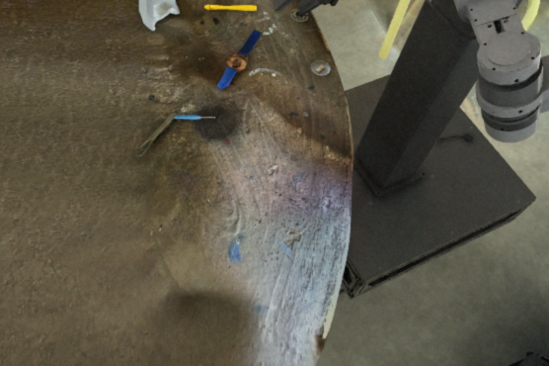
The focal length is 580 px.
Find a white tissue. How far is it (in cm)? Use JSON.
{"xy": [160, 9], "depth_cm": 111.0}
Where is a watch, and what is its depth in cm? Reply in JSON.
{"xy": [245, 49], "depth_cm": 106.7}
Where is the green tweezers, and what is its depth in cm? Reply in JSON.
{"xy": [148, 143], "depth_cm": 94.6}
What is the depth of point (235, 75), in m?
1.04
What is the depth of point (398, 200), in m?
1.63
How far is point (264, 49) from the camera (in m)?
1.08
